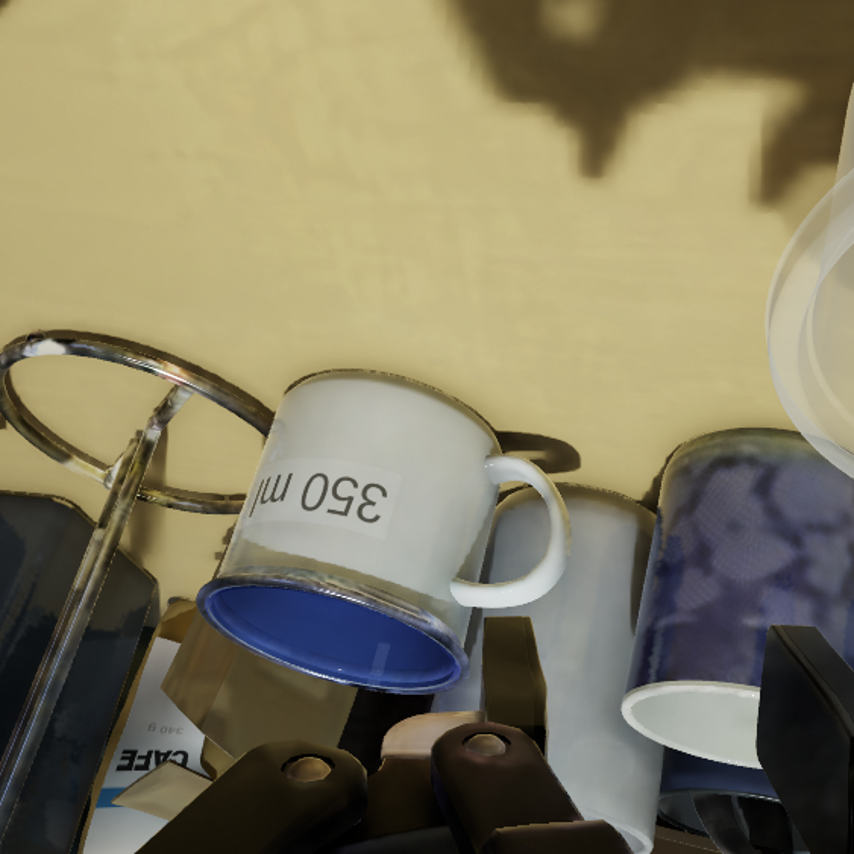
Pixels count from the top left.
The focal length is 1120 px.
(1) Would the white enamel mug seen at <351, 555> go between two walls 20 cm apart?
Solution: Yes
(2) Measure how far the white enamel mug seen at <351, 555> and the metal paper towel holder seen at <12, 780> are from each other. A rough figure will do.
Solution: Approx. 15 cm
